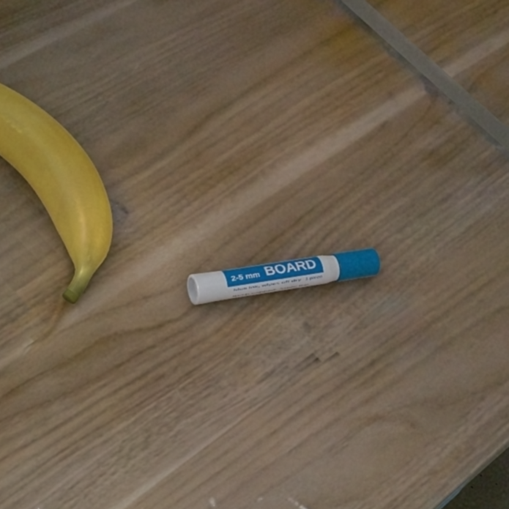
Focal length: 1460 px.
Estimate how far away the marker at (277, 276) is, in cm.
89.7
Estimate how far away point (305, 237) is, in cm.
91.2
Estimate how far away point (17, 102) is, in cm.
87.3
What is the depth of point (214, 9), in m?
1.01
